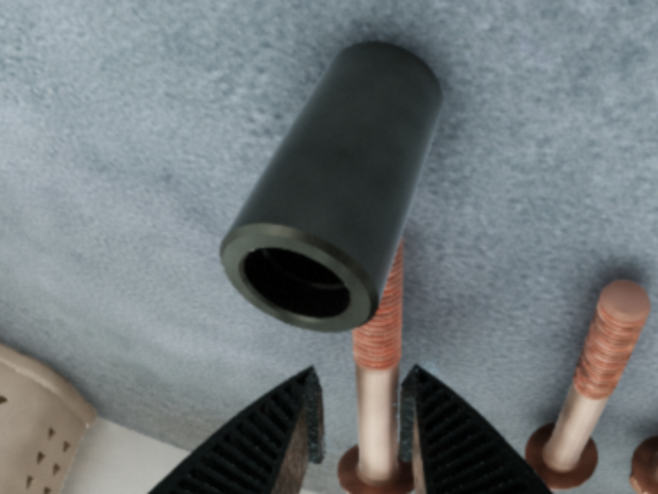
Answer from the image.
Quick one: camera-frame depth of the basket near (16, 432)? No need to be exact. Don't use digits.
Twenty-five centimetres.
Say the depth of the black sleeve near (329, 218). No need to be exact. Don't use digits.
Five centimetres.
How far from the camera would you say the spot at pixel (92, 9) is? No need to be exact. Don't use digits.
Nine centimetres.
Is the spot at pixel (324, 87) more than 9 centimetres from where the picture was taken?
No.
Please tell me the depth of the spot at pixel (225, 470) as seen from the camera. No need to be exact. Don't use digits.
Nine centimetres.
